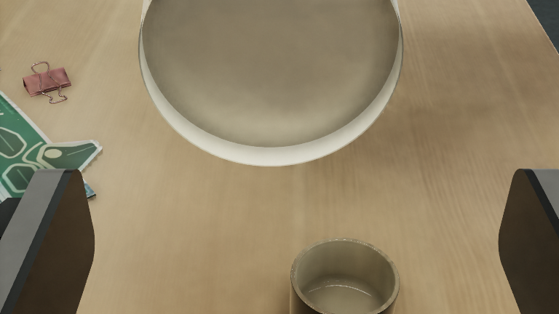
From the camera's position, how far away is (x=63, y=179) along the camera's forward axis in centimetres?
11.5

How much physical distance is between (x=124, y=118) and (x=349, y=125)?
0.393 meters

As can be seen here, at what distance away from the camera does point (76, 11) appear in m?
0.667

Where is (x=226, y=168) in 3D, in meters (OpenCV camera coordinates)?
(-0.038, 0.008, 0.475)

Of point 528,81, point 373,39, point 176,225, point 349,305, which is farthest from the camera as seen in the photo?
point 528,81

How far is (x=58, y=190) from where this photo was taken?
11.3 centimetres

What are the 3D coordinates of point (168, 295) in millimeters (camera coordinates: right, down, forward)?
(-64, 79, 382)

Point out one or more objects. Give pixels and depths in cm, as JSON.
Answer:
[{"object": "pink binder clip", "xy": [44, 82], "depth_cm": 54.8}]

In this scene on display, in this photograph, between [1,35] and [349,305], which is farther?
[1,35]

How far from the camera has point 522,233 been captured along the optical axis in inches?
4.65

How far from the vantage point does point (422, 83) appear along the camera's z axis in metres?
0.573

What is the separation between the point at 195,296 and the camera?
0.382 meters

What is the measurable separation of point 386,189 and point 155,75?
0.333 m

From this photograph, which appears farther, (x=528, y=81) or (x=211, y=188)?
(x=528, y=81)

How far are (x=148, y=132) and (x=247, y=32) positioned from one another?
1.242ft

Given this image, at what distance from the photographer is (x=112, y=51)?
60.5cm

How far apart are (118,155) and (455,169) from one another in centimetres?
24.4

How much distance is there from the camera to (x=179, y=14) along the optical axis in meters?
0.137
